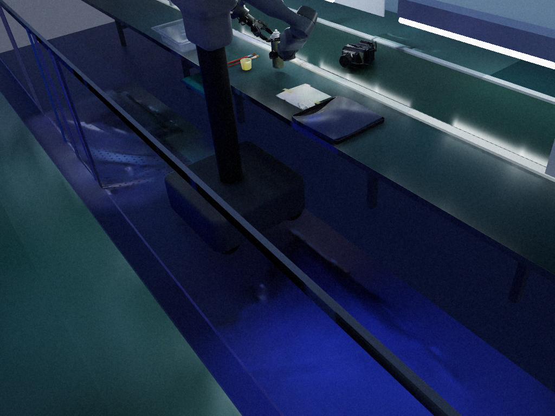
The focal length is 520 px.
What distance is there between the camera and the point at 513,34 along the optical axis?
1.686 meters

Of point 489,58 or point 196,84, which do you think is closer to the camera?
point 489,58

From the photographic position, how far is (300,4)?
3.730 m

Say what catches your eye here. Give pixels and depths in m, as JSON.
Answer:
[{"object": "dark rectangular slab", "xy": [321, 121], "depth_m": 2.269}, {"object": "black projector housing", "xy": [361, 54], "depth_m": 2.709}, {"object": "white board", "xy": [305, 90], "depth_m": 2.603}]

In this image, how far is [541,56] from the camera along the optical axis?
163.9cm

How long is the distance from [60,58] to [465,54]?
7.106 feet

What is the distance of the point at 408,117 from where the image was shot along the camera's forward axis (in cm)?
231.9

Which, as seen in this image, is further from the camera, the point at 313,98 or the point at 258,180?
the point at 258,180

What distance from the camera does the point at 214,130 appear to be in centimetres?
253.6

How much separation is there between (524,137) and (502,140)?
0.095m

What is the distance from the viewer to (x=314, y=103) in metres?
2.489

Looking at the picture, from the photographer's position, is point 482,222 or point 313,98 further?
point 313,98

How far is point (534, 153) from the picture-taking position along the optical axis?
2.024 m

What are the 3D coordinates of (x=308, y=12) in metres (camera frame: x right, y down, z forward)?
(0.122, -0.781, 2.062)

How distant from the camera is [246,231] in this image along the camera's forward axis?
4.728ft

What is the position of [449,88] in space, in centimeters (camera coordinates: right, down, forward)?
(83.6, -58.5, 251.5)

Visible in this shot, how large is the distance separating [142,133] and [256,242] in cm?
77.2

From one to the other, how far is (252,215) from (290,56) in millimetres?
792
